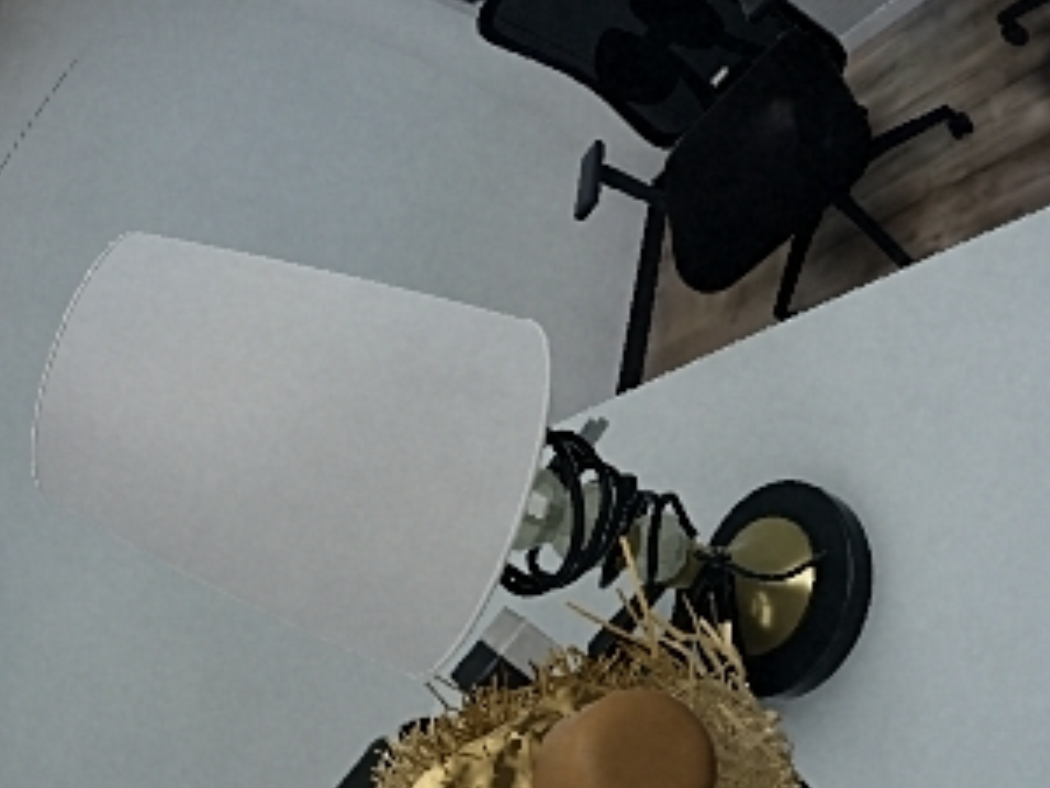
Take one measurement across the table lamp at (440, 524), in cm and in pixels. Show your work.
Physical size ~ 14.3 cm
Edges: (380, 661), (531, 319)
Apparent size = sqrt((531 - 380)**2 + (661 - 319)**2) = 374 px
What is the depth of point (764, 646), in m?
0.35
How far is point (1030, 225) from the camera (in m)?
0.29
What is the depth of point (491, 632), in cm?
31.1
